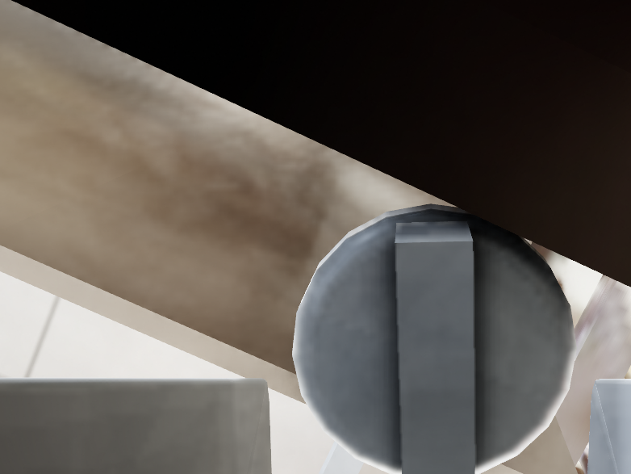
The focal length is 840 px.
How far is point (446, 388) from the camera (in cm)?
8.9
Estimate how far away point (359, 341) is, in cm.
9.8
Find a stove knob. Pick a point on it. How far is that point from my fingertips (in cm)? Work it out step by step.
Where the fingertips would meet: pixel (429, 445), depth ≈ 8.1 cm
Stove knob: pixel (407, 304), depth ≈ 8.7 cm
Ahead = object depth - fingertip depth = 8.7 - 8.1 = 0.6 cm
Right of the fingertips ≈ -0.2 cm
Down from the fingertips ≈ -1.3 cm
Straight-line distance = √(ahead² + right² + down²) = √(0.6² + (-0.2)² + (-1.3)²) = 1.4 cm
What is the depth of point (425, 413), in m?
0.09
